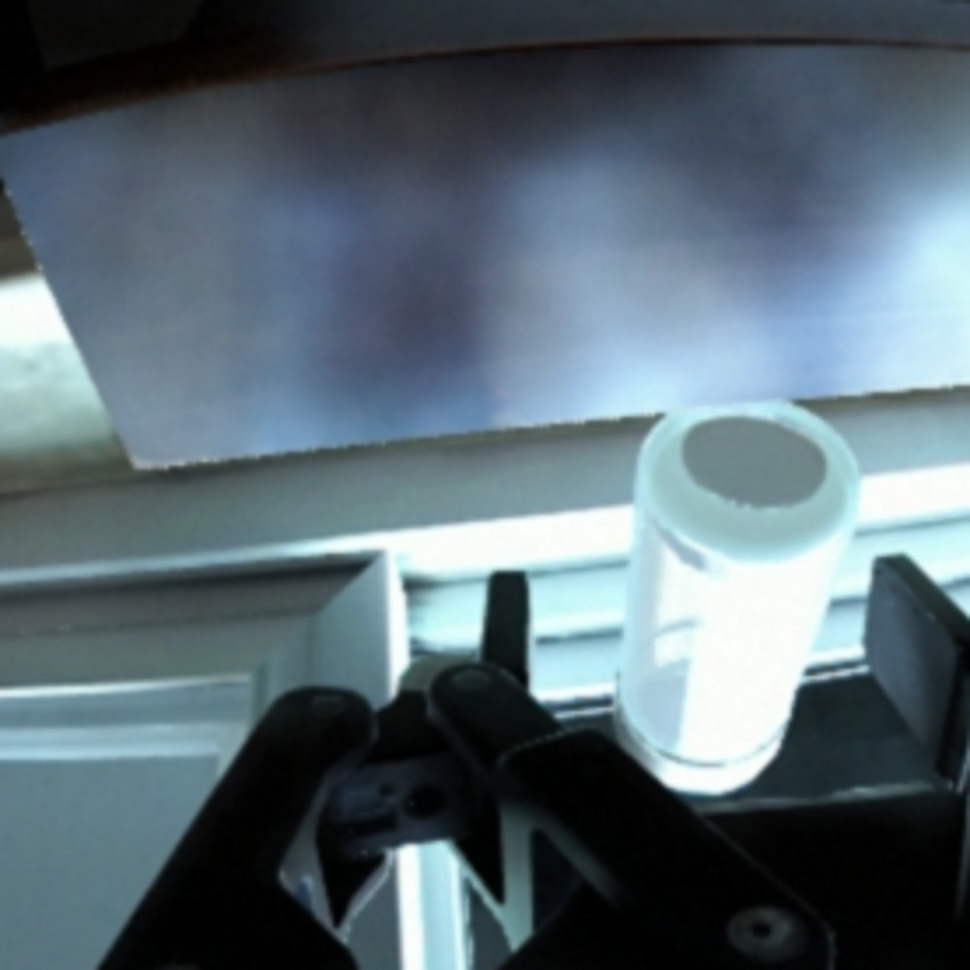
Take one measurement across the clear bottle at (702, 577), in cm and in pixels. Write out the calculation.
Physical size ≈ 4.0 cm
Edge pixels: (627, 571), (832, 589)
Size in the image = √((832 − 627)² + (589 − 571)²) = 206 px
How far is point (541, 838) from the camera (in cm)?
9.2
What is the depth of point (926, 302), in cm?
12.9
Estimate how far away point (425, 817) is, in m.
0.11
